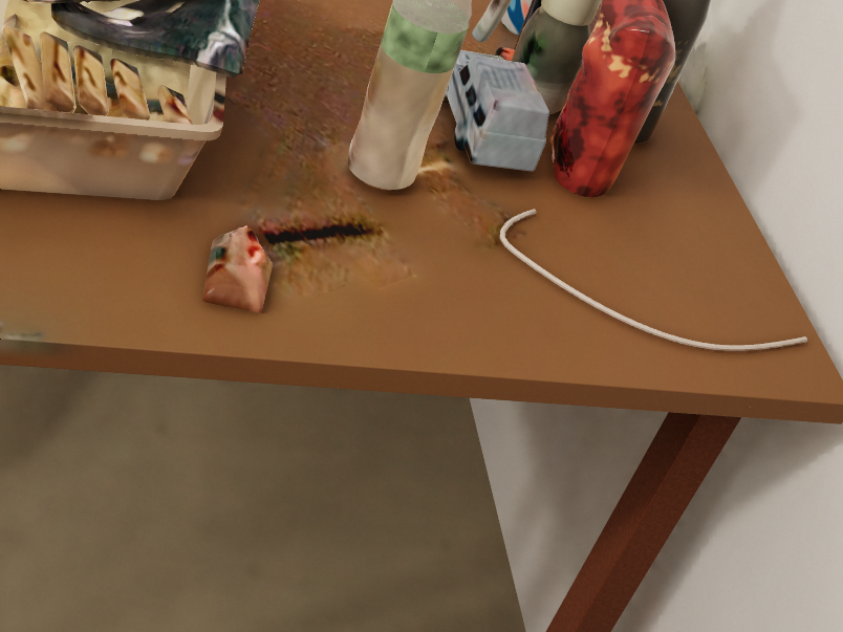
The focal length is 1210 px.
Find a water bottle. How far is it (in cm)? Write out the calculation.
Pixel: (383, 146)
Edges: (378, 51), (451, 76)
Apparent size = sqrt((451 - 378)**2 + (76 - 51)**2) = 77 px
Actual size ~ 6.3 cm
Depth = focal length * actual size / apparent size = 1210 * 6.3 / 77 = 99.0 cm
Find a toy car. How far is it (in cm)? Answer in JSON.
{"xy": [490, 85], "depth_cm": 110.1}
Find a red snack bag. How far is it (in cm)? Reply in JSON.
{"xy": [592, 159], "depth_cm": 112.5}
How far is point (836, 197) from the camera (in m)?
1.13
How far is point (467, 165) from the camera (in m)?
1.13
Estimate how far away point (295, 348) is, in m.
0.87
